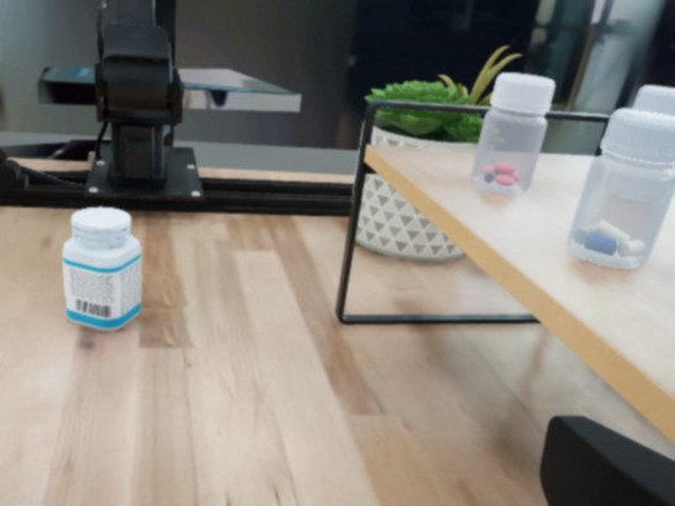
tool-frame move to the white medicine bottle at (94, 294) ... Left by 12 centimeters, down by 12 centimeters, forward by 36 centimeters.
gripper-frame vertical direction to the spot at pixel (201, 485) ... Down.
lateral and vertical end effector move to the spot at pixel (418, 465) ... Right by 9 centimeters, down by 18 centimeters.
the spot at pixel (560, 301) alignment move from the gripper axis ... Right by 11 centimeters, down by 4 centimeters.
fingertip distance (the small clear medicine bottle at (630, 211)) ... 24 centimeters.
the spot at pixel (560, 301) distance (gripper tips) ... 20 centimeters.
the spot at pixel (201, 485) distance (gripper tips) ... 27 centimeters.
